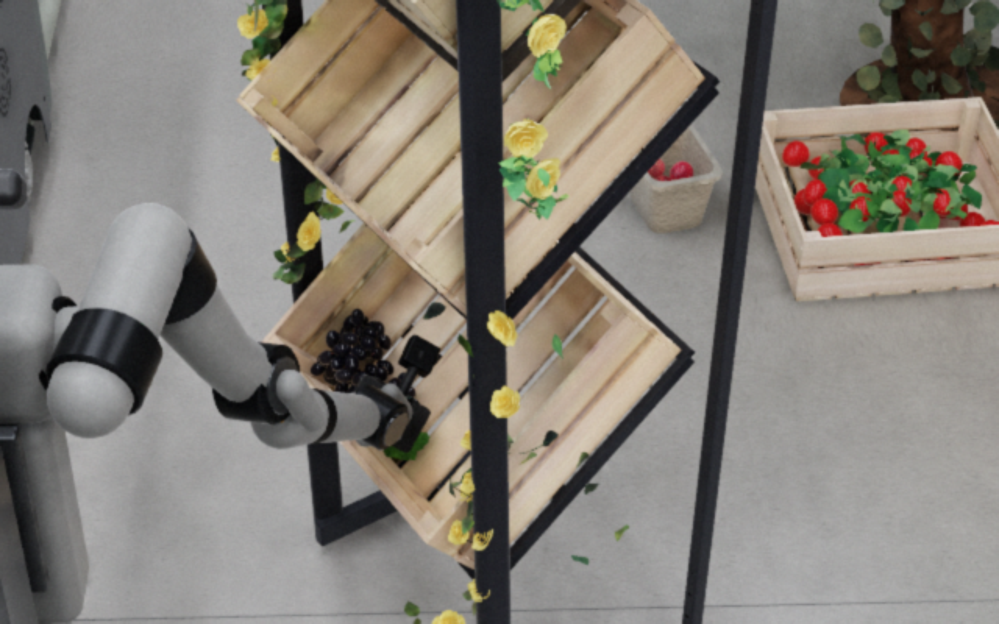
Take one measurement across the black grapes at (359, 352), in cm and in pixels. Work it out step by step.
Actual size ~ 11.1 cm
Edge pixels: (329, 383), (385, 327)
Size in pixels = sqrt((385 - 329)**2 + (383 - 327)**2) = 79 px
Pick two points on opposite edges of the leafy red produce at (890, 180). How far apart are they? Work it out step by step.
Actual size ~ 32.6 cm
Edge pixels: (805, 187), (975, 175)
Size in pixels = sqrt((975 - 805)**2 + (187 - 175)**2) = 170 px
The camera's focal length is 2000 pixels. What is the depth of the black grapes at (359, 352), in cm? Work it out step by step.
Depth = focal length * actual size / size in pixels = 2000 * 11.1 / 79 = 281.0 cm
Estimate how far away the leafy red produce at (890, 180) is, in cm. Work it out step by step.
Depth = focal length * actual size / size in pixels = 2000 * 32.6 / 170 = 383.5 cm
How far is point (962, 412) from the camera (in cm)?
334.7
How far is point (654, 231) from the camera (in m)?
3.71
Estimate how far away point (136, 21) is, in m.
4.25
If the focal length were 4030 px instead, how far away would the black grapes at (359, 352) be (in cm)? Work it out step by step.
Depth = focal length * actual size / size in pixels = 4030 * 11.1 / 79 = 566.2 cm
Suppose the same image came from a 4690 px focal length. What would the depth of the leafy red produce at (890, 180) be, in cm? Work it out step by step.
Depth = focal length * actual size / size in pixels = 4690 * 32.6 / 170 = 899.4 cm
